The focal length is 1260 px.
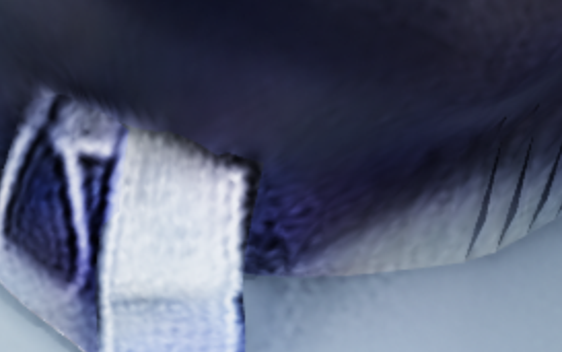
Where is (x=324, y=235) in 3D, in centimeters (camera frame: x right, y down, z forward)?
(1.4, 1.9, 39.7)

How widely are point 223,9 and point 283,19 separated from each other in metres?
0.017

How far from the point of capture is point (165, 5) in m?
0.354

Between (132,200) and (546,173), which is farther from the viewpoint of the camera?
(546,173)

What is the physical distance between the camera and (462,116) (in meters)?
0.380

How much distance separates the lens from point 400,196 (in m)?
0.406

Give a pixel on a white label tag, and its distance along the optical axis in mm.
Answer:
(143, 256), 361 mm

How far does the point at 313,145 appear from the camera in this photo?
0.365m

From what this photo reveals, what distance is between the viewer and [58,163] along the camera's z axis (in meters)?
0.375

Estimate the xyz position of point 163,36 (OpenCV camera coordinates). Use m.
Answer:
(-0.033, -0.040, 0.356)

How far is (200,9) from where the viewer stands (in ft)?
1.153

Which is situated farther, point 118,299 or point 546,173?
point 546,173

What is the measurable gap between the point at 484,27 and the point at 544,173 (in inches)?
3.06

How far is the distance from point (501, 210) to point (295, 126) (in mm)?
93

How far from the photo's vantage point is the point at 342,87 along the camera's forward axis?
359 mm

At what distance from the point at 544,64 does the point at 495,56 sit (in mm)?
16

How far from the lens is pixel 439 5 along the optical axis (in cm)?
36.3
